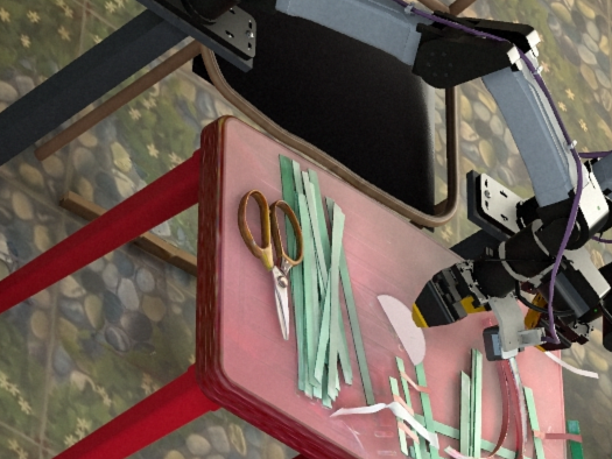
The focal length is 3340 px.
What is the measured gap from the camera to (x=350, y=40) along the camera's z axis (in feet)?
15.775

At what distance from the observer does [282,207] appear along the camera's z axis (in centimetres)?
415.1

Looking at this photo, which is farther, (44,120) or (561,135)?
(44,120)

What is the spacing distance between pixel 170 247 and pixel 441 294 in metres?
0.743

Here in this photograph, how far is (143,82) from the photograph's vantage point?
454.8cm

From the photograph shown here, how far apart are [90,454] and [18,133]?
0.508 m

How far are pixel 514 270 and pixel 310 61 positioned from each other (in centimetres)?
70.8

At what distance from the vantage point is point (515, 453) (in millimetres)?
4284

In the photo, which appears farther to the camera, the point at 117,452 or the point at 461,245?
the point at 461,245

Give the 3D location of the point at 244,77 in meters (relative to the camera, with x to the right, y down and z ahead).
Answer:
(-0.085, -0.208, 4.571)

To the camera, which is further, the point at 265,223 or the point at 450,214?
the point at 450,214

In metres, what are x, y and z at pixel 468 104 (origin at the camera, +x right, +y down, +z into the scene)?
(0.271, -0.209, 5.576)

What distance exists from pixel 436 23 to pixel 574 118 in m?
1.766

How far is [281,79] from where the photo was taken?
463.4 cm

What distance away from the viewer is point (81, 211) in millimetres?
4674

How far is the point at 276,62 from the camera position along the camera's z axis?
4.645 m

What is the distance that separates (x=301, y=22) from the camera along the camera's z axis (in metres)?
4.736
